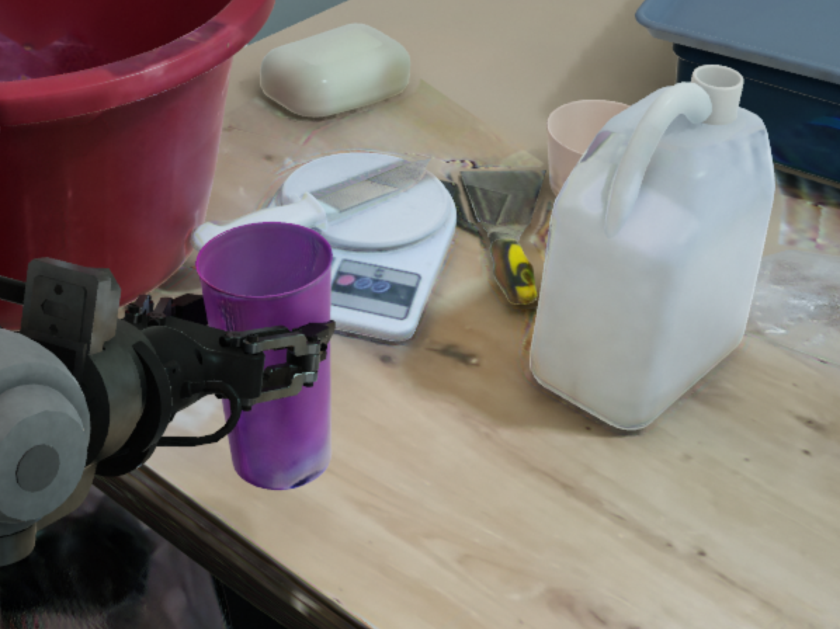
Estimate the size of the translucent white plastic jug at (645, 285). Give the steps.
Physical span ≈ 26.2 cm
Opposite edges: (616, 427), (688, 82)
Span in the image = sqrt((688 - 616)^2 + (427 - 82)^2) = 352 px
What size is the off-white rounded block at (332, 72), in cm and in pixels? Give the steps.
Physical span ≈ 14.7 cm
Opposite edges: (265, 94), (405, 49)
Span in the image = sqrt((405 - 265)^2 + (94 - 49)^2) = 147 px
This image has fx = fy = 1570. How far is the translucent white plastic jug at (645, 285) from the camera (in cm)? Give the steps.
Depth = focal length * physical span / span in the image = 1570 * 26.2 / 352 = 116.9 cm
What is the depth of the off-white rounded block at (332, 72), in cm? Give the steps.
Depth = focal length * physical span / span in the image = 1570 * 14.7 / 147 = 157.0 cm
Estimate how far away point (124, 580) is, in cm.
196.9
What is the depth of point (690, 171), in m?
1.071
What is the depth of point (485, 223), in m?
1.373
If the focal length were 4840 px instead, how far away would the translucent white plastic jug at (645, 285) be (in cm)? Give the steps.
Depth = focal length * physical span / span in the image = 4840 * 26.2 / 352 = 360.2 cm
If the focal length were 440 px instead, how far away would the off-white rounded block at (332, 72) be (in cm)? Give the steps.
Depth = focal length * physical span / span in the image = 440 * 14.7 / 147 = 44.0 cm
